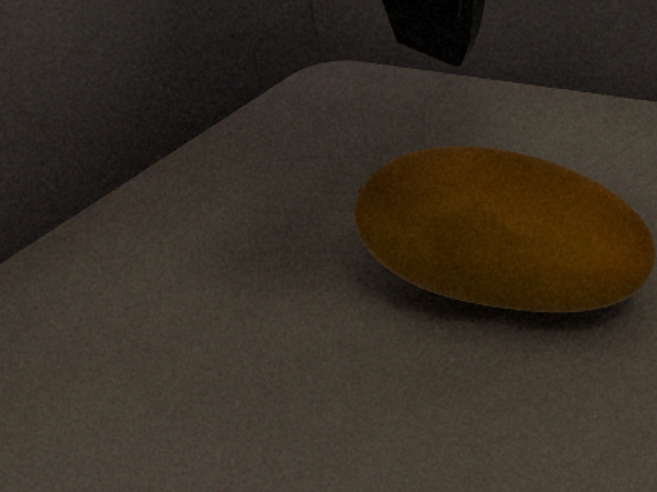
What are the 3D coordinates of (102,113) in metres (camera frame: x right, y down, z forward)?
(-0.100, -0.059, 0.663)

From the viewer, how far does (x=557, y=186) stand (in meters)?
0.495

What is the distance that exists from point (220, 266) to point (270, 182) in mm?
72

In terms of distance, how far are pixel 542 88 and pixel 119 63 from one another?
19.7 centimetres

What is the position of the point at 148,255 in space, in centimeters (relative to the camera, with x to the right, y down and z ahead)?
(-7.3, 0.4, 61.1)

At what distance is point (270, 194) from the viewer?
0.642 m

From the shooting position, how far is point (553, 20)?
2.227ft

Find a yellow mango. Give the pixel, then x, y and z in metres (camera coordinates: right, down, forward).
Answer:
(450, 223), at (0.042, -0.008, 0.500)

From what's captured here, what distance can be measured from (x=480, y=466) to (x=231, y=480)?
0.262 ft

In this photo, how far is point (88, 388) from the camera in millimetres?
532

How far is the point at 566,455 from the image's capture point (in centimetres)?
45.1

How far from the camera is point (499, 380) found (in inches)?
19.38

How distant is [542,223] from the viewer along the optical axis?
488 mm

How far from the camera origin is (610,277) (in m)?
0.481
